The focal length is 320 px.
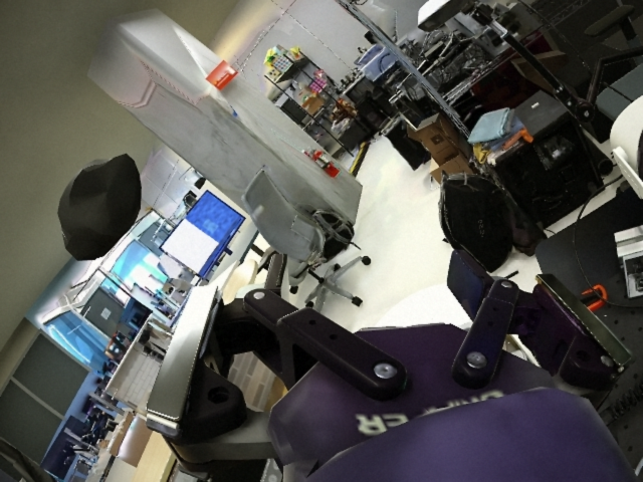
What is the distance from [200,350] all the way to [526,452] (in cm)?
8.2

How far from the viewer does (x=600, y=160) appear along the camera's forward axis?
1.044 metres

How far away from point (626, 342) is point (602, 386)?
317 mm

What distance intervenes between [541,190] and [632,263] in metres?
1.140

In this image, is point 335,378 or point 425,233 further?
point 425,233

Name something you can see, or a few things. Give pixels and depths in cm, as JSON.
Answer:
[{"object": "desk chair", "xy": [302, 251], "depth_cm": 199.4}, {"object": "blue folded cloth", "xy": [515, 127], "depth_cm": 103.9}, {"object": "black backpack", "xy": [502, 205], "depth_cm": 116.2}]

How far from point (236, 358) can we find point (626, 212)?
0.727 m

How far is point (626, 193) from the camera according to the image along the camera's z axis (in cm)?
33.9

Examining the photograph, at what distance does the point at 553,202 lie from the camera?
1.207 meters

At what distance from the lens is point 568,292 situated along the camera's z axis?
10.0 cm

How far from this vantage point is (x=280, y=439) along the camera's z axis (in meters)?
0.064

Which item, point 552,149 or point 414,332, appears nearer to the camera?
point 414,332

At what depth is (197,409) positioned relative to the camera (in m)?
0.065

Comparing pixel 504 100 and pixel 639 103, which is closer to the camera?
pixel 639 103

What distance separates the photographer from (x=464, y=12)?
0.315 meters

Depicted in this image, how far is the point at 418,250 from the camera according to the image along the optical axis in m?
1.979

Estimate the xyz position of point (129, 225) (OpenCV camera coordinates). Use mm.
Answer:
(-37, -3, 55)

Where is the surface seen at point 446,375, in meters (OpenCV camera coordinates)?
(0.034, 0.036, 0.078)
